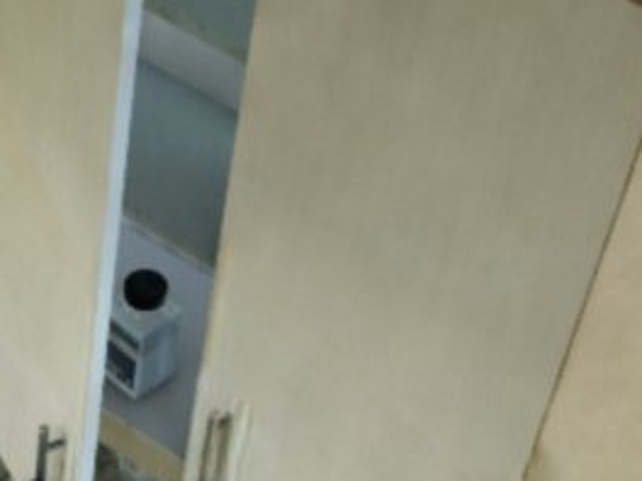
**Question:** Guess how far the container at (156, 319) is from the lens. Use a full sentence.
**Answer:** The distance between the camera and the container at (156, 319) comes out to 2.48 meters.

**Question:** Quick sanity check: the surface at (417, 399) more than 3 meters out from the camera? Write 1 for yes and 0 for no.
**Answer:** 0

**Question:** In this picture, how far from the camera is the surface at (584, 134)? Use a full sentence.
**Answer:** Relative to the camera, the surface at (584, 134) sits at a depth of 1.80 meters.

